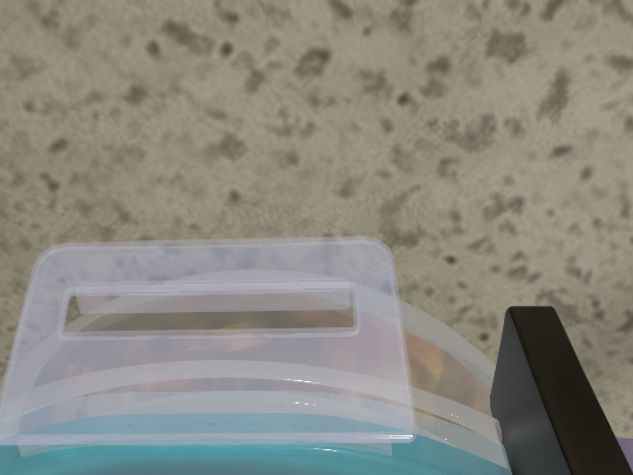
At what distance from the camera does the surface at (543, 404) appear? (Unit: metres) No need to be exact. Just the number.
0.10
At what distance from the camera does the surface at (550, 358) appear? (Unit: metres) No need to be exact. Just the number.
0.10
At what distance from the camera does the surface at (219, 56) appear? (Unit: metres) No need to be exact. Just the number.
0.16
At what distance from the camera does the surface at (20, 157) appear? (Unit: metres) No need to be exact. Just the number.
0.17
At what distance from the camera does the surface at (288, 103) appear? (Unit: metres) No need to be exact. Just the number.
0.16
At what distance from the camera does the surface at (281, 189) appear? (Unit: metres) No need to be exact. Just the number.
0.17
